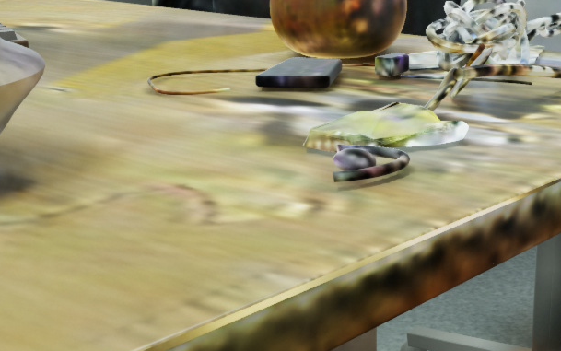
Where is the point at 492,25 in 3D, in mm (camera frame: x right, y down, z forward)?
(149, -106, 586)

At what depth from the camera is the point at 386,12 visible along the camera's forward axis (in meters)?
0.661

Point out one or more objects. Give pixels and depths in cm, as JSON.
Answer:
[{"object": "phone", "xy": [304, 78], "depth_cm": 55.8}]

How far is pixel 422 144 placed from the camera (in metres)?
0.408

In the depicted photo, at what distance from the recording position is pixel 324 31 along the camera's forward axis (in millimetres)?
657

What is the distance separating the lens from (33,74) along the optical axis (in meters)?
0.379

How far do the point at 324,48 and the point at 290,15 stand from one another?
3.7 cm

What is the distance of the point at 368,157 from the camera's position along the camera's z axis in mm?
368

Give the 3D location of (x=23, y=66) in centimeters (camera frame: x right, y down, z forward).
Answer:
(-10.7, -4.6, 37.7)

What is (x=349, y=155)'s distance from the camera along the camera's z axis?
364mm

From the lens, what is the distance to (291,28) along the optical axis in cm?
67.1

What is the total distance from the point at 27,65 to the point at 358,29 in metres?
0.329

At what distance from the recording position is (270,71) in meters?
0.582
